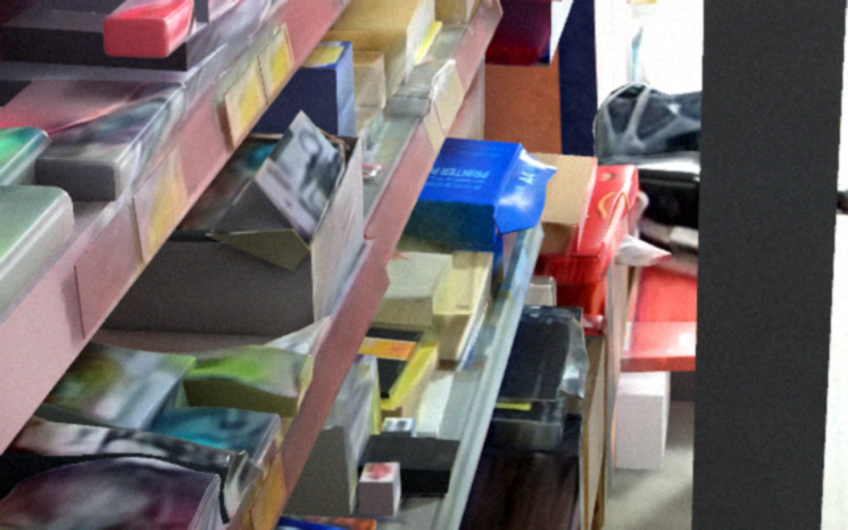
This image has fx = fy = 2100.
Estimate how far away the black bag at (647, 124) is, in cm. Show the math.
Actual size ≈ 11.8 cm
Edge pixels: (645, 82), (650, 154)
Size in the image = √((650 - 645)² + (154 - 82)²) = 72 px
Distance from the camera = focal length × actual size / size in the image = 2100 × 11.8 / 72 = 344.2 cm
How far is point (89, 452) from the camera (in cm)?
133.5
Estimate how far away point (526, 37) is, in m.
2.777
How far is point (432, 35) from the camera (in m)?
2.387
